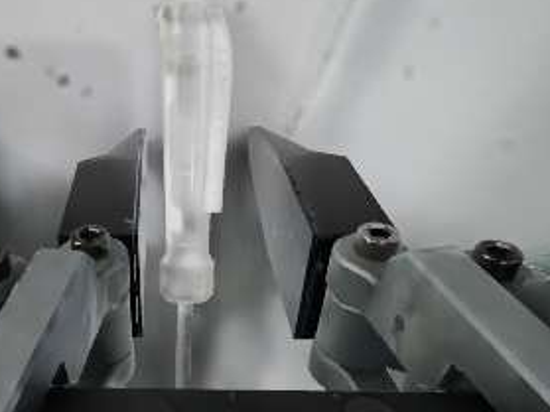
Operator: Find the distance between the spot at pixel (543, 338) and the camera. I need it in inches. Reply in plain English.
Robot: Around 2.1 in.
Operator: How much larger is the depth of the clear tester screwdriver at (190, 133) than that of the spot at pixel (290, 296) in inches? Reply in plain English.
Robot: Around 1.1 in, I think.
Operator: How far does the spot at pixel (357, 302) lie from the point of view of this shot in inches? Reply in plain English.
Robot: Approximately 2.9 in.
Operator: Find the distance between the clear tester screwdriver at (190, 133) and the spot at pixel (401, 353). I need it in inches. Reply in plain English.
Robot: Around 2.9 in, point to point.
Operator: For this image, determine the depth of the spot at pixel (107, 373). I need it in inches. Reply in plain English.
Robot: That's 2.8 in.
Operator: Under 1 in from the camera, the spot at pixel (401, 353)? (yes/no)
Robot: No
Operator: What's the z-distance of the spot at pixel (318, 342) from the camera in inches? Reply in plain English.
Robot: About 3.2 in.
